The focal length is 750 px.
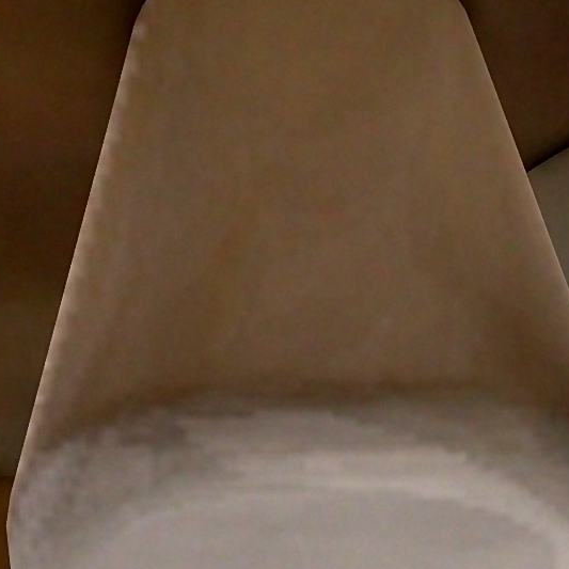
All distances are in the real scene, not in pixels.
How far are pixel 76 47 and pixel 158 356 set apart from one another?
0.162 metres

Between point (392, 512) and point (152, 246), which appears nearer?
point (392, 512)

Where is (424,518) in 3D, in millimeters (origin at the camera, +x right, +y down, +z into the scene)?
(16, 26, 85)

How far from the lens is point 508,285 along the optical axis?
10.1 centimetres

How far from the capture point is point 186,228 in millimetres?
107

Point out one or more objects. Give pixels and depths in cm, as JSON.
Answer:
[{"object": "cup", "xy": [333, 132], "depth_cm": 12.5}]

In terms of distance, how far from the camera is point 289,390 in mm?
82

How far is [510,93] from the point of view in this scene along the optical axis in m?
0.230

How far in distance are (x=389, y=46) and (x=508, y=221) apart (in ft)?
0.194

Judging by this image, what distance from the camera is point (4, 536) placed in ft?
1.011

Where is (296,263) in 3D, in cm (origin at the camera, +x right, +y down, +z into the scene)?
(0.2, -0.3, 9.8)

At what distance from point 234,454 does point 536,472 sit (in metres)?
0.034

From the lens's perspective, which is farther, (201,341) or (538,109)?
(538,109)

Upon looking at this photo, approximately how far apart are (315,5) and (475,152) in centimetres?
6.6

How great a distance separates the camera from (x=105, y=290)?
0.104 metres

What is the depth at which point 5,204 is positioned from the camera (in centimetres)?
25.3

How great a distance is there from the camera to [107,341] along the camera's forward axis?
0.095 meters

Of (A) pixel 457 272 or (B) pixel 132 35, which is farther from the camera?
(B) pixel 132 35
